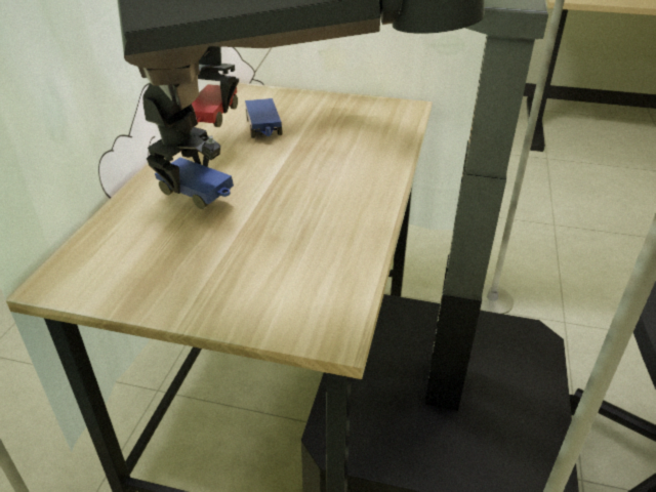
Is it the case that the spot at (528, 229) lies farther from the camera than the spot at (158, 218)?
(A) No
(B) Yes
(B) Yes
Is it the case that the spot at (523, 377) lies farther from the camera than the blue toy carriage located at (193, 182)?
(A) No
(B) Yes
(B) Yes
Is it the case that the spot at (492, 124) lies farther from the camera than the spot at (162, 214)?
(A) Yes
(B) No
(B) No
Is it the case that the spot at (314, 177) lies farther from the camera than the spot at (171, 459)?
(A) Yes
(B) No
(B) No
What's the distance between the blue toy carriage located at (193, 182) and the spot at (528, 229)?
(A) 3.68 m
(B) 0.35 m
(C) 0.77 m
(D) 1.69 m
(D) 1.69 m
